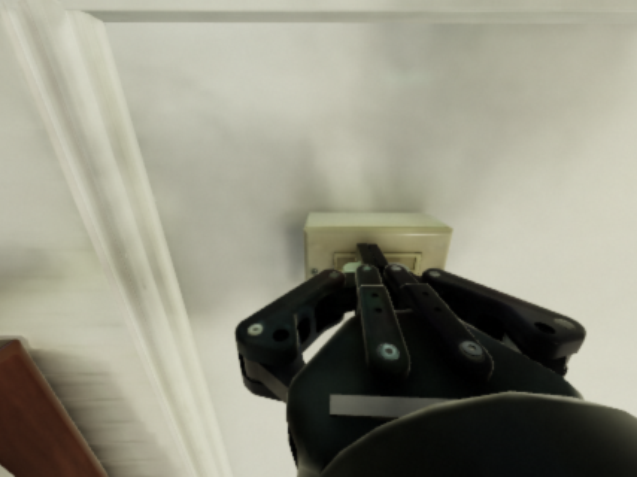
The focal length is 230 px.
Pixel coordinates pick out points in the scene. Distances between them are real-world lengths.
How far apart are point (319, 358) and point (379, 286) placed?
39mm

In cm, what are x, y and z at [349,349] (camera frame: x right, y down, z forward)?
(1.1, 3.7, 7.5)

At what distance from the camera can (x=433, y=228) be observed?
16.9 cm

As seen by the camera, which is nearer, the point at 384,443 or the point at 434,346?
the point at 384,443

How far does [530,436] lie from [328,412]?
0.043 m

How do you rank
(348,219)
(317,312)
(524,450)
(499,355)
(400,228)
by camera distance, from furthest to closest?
(348,219)
(400,228)
(317,312)
(499,355)
(524,450)

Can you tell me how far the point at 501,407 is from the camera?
0.031 m

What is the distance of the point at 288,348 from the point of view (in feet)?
0.245

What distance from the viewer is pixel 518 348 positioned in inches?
3.24

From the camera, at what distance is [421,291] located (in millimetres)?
94

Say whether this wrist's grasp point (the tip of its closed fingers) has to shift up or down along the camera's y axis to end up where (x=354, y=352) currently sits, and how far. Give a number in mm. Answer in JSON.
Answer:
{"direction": "down", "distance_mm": 24}

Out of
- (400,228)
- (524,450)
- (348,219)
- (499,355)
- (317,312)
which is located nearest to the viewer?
(524,450)

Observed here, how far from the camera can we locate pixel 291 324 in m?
0.084

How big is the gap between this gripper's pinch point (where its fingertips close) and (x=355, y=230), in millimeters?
19

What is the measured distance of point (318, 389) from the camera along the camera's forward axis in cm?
6.3

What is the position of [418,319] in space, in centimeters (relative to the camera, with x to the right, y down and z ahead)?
(3.9, 3.2, 8.8)

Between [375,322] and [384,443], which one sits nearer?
[384,443]

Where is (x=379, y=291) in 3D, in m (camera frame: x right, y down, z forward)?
(0.025, 0.022, 0.094)

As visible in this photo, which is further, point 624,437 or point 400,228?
point 400,228

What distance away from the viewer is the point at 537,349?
0.249 ft

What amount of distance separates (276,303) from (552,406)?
8.2cm

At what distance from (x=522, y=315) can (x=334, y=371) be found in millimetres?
75

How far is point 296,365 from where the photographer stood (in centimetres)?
7.8

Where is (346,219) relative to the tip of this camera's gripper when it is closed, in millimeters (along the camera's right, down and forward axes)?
(-10, -28, 25)

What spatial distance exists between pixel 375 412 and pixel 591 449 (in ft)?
0.131

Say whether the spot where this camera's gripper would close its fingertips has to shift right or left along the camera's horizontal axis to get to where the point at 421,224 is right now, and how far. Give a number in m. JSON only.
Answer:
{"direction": "right", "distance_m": 0.047}

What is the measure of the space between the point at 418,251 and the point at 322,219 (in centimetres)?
7.9
